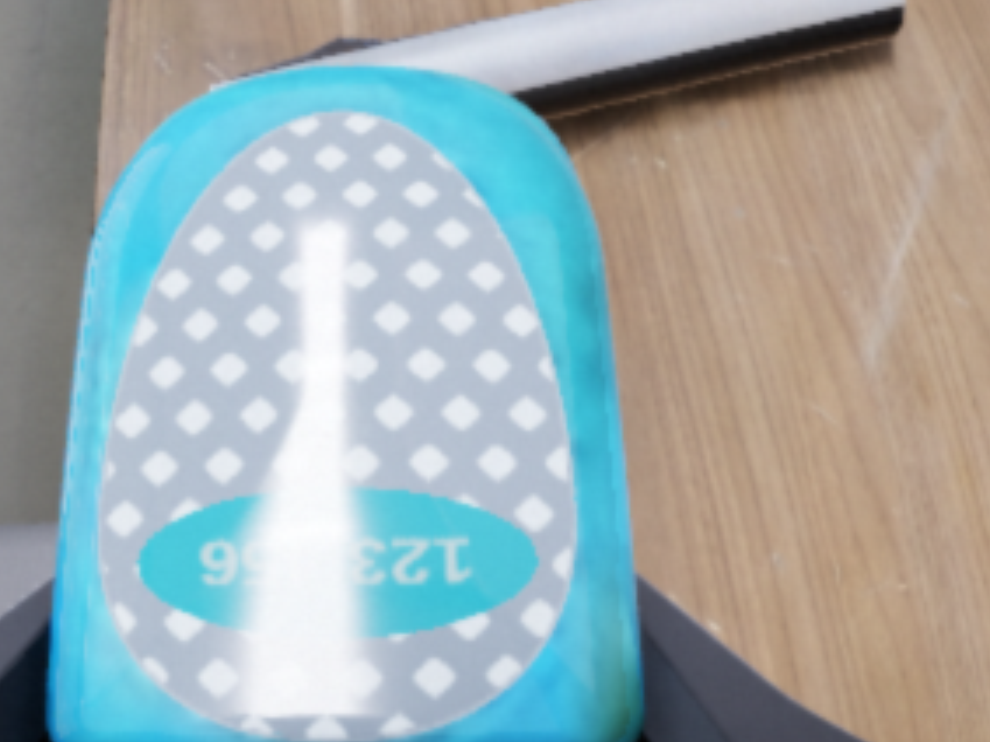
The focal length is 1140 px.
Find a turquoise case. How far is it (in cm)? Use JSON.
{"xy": [274, 691], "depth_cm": 8.6}
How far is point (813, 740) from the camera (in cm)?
7.0
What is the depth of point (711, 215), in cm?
46.7
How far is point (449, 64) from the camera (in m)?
0.447
